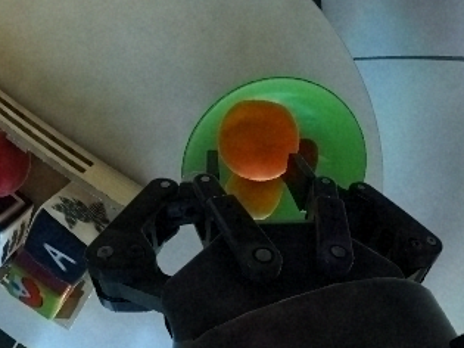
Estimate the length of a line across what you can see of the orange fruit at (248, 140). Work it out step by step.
Real size ≈ 6.5 cm
Edge pixels: (218, 140), (298, 140)
Apparent size = 298 - 218 = 80 px
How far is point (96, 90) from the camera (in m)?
0.26
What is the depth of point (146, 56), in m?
0.25
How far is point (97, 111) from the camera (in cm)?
27.2
